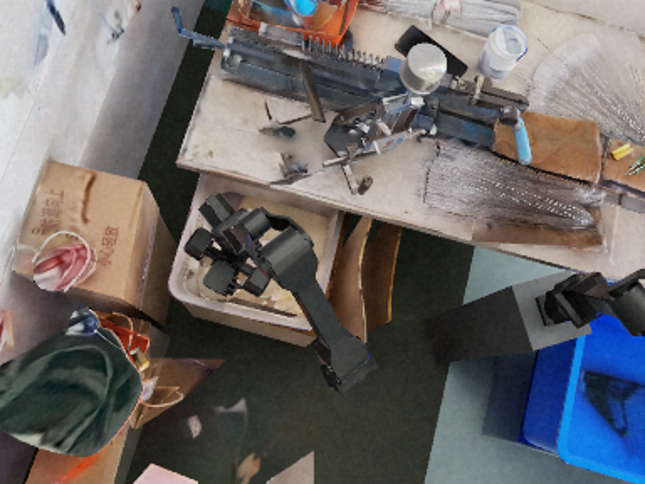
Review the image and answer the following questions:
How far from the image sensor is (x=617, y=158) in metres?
1.280

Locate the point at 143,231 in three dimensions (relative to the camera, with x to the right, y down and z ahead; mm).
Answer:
(-384, -23, 1332)

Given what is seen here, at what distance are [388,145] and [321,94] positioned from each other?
0.187m

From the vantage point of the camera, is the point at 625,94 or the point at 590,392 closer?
the point at 625,94

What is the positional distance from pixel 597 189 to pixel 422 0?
0.562 m

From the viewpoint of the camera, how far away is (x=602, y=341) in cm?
167.0

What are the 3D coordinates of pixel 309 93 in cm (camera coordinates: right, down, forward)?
(-2.4, -29.4, 121.5)

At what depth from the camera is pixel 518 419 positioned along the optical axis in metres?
1.624

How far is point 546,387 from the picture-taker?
150.8 centimetres

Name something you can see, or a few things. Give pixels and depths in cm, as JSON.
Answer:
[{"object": "dark green bag", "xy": [29, 390], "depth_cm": 111.1}, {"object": "white cup", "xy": [496, 63], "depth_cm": 127.9}, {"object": "dark blue machine", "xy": [403, 89], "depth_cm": 121.5}]

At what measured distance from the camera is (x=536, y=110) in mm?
1317

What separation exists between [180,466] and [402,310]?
2.609ft

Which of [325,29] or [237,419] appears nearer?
[325,29]

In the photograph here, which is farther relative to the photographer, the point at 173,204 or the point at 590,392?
the point at 173,204

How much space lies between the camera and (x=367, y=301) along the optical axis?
1558mm

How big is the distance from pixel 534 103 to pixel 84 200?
3.191 ft

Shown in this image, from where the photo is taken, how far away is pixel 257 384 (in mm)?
1810

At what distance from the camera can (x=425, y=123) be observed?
1.269m
